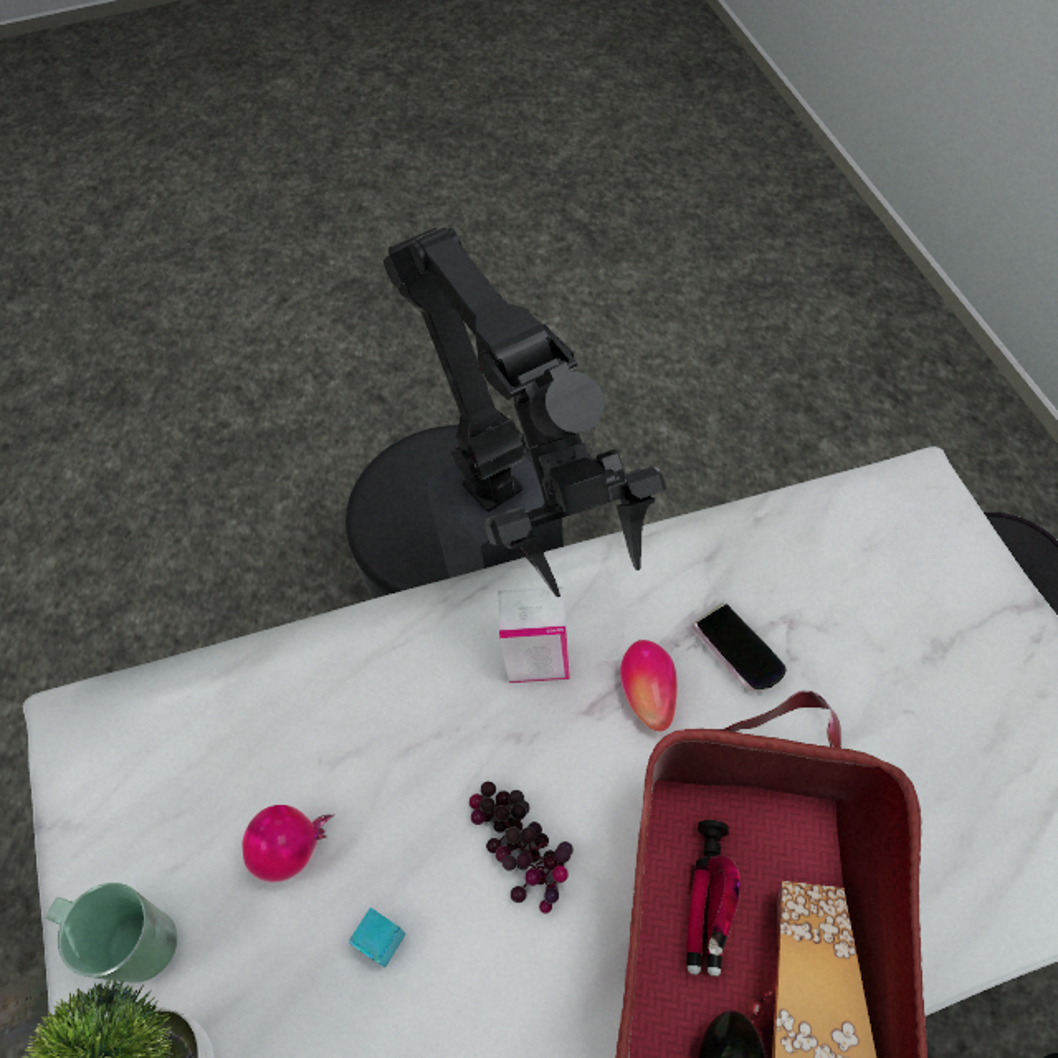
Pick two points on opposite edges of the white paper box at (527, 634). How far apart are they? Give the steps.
Actual span ~ 7.8 cm
Endpoints: (499, 637), (567, 632)
Span in pixels = sqrt((567 - 499)**2 + (637 - 632)**2) = 68 px
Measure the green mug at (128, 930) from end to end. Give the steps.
Actual span ~ 11.7 cm
Endpoints: (59, 952), (171, 917)
Span in pixels = sqrt((171 - 59)**2 + (952 - 917)**2) = 117 px
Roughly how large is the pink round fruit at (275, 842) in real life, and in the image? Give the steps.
Actual span ~ 8.0 cm
Endpoints: (243, 837), (315, 850)
Span in pixels = sqrt((315 - 243)**2 + (850 - 837)**2) = 73 px
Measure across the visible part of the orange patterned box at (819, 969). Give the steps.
Actual span ~ 8.0 cm
Endpoints: (776, 969), (859, 969)
Span in pixels = 859 - 776 = 83 px
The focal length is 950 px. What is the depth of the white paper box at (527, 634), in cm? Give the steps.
Distance = focal length * actual span / span in pixels = 950 * 7.8 / 68 = 109.0 cm
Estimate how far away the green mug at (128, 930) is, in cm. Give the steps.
Distance = focal length * actual span / span in pixels = 950 * 11.7 / 117 = 95.0 cm
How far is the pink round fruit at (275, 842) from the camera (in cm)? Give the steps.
Distance = focal length * actual span / span in pixels = 950 * 8.0 / 73 = 104.1 cm
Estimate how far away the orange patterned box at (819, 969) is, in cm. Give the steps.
Distance = focal length * actual span / span in pixels = 950 * 8.0 / 83 = 91.6 cm
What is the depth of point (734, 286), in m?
2.571
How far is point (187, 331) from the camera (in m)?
2.601
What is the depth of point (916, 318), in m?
2.470
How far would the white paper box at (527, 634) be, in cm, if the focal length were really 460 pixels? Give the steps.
Distance = focal length * actual span / span in pixels = 460 * 7.8 / 68 = 52.8 cm
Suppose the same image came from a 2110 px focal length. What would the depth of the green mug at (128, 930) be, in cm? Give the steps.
Distance = focal length * actual span / span in pixels = 2110 * 11.7 / 117 = 211.0 cm
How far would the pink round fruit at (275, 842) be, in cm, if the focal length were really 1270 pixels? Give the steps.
Distance = focal length * actual span / span in pixels = 1270 * 8.0 / 73 = 139.2 cm
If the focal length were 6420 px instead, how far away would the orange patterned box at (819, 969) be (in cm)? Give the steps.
Distance = focal length * actual span / span in pixels = 6420 * 8.0 / 83 = 618.8 cm
